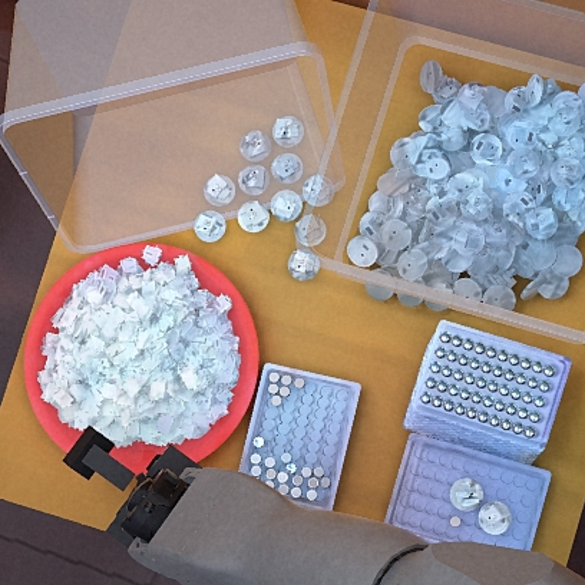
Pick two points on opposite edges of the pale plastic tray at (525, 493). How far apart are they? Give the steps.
Real span ~ 14.5 cm
Edge pixels: (396, 480), (538, 520)
Span in pixels = sqrt((538 - 396)**2 + (520 - 480)**2) = 148 px
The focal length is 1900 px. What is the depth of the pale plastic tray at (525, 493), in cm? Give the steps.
Distance = focal length * real span / span in pixels = 1900 * 14.5 / 148 = 186.1 cm
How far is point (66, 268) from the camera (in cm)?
195.6
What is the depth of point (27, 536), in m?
2.456
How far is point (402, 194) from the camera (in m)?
1.887
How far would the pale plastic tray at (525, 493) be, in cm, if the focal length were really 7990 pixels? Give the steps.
Distance = focal length * real span / span in pixels = 7990 * 14.5 / 148 = 782.8 cm
